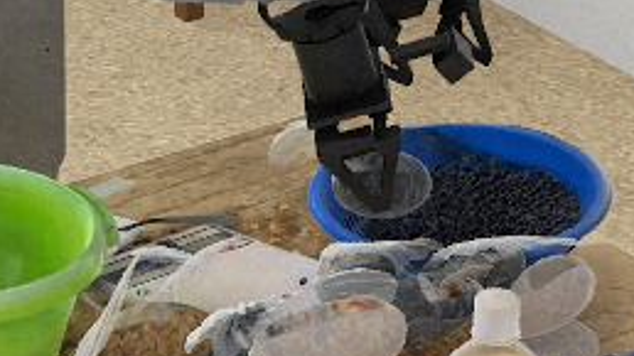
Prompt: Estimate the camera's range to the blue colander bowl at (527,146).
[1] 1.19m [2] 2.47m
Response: [2]

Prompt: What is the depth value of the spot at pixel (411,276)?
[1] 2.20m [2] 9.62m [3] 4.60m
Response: [1]

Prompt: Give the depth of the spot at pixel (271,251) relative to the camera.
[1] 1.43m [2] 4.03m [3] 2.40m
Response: [3]

